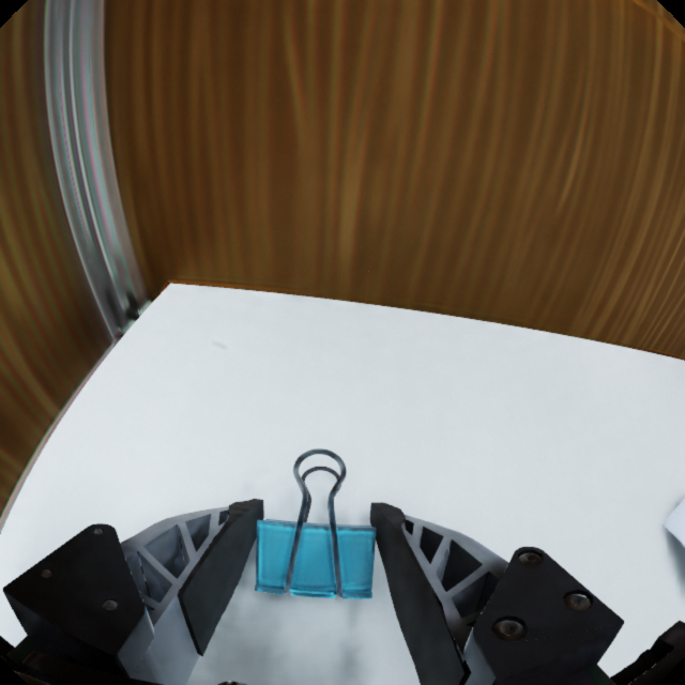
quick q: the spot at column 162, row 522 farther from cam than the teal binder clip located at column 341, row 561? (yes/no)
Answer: No
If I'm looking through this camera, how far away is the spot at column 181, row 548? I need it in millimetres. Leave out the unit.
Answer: 68
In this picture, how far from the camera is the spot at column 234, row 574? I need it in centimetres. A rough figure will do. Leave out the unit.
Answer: 7
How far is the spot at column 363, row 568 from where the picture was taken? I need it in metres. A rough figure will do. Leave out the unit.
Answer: 0.09
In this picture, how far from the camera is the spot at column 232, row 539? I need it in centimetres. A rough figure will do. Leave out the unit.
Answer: 7
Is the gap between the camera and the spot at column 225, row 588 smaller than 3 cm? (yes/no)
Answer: No
